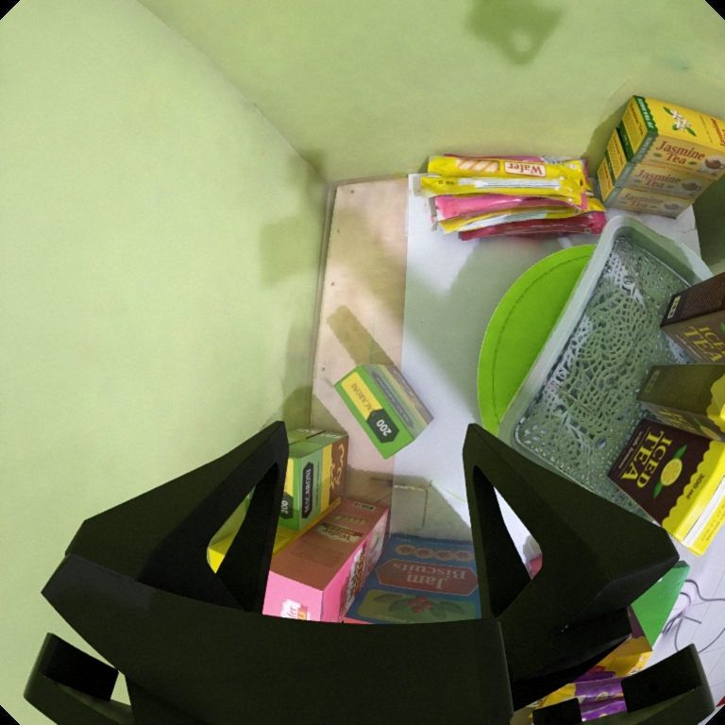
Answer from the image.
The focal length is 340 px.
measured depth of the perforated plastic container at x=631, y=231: 0.225 m
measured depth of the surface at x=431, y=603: 0.293 m
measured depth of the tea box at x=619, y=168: 0.282 m
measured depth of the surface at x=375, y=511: 0.446 m
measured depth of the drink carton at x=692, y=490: 0.122 m
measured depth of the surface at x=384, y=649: 0.031 m
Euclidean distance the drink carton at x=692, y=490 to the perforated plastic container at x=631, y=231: 0.222 m
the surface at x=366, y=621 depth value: 0.268 m
